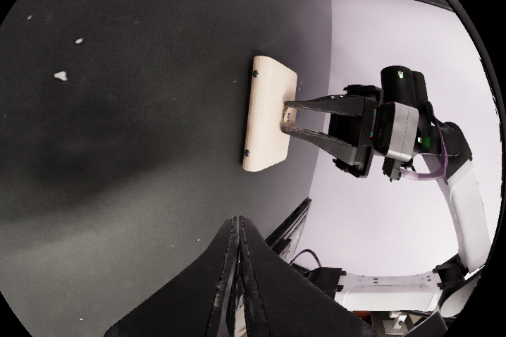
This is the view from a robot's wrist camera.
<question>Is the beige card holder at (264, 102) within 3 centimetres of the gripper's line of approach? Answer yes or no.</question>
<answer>no</answer>
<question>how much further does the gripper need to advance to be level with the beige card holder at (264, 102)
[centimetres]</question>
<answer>9.1</answer>
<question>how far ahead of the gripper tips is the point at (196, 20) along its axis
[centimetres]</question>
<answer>5.6</answer>
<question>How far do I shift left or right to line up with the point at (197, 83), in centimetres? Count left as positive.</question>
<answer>+2.7</answer>
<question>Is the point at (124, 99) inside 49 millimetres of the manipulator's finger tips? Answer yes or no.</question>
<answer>no</answer>
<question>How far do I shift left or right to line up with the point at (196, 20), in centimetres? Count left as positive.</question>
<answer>+2.7</answer>
